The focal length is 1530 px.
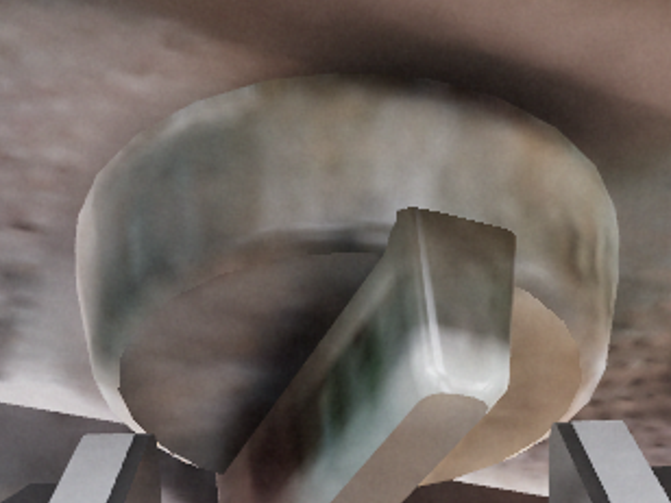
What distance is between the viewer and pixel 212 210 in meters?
0.15

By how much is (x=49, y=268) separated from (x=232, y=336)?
0.106ft

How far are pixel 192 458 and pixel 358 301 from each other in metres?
0.04

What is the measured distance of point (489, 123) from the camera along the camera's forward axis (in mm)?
157

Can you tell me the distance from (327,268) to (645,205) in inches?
1.72

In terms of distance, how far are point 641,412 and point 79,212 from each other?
0.09 meters

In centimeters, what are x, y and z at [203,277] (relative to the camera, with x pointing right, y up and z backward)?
(-1.3, -0.3, -15.5)

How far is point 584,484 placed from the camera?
13.4 centimetres

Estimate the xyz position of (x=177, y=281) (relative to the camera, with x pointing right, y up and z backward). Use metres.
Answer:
(-0.016, -0.003, -0.156)

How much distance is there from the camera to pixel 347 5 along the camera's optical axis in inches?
5.87

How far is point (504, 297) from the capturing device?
0.15 meters

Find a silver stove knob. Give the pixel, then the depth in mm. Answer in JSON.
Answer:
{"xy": [428, 332], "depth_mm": 143}

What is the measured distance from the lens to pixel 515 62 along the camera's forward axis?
0.512 ft

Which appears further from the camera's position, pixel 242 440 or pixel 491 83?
pixel 242 440

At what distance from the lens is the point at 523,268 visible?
0.510ft

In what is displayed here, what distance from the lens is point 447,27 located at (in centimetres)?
15.2

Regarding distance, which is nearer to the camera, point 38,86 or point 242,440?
point 38,86
